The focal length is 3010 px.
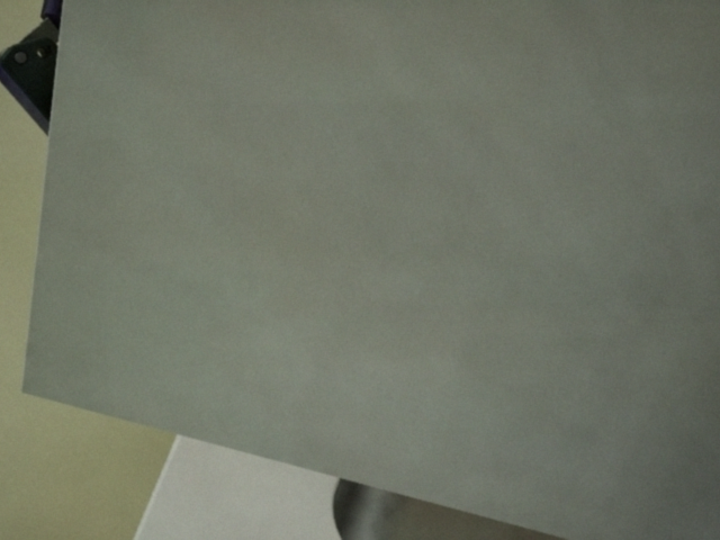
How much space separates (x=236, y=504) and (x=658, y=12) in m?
0.874

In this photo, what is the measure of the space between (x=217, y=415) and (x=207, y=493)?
1.796 feet

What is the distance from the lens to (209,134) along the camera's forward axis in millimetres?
1111

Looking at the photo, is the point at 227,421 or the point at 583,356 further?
the point at 227,421

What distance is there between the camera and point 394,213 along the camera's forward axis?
1.128 m

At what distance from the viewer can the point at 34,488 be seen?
2763 millimetres

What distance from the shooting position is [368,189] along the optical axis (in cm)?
111.9

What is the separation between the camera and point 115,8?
3.478 ft

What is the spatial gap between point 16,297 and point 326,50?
6.042 feet

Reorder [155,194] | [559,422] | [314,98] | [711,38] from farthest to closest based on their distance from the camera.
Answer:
[559,422], [155,194], [314,98], [711,38]

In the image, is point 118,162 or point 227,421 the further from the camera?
point 227,421

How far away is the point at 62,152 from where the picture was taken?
1142 millimetres

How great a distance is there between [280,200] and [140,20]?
108mm

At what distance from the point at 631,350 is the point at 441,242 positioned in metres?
0.092

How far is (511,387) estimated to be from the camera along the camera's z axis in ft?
3.978

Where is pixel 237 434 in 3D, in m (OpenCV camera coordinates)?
(-0.052, 0.071, 1.293)

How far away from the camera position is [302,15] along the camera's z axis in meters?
1.040

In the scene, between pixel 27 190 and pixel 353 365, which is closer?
pixel 353 365

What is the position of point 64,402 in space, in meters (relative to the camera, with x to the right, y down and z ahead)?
(-0.128, 0.057, 1.302)

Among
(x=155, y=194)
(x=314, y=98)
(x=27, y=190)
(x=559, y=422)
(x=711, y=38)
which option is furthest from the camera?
(x=27, y=190)

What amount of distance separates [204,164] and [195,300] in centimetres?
9.7

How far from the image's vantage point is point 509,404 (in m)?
1.224

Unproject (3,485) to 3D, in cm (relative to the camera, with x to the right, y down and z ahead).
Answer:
(-32.6, 19.7, 276.0)
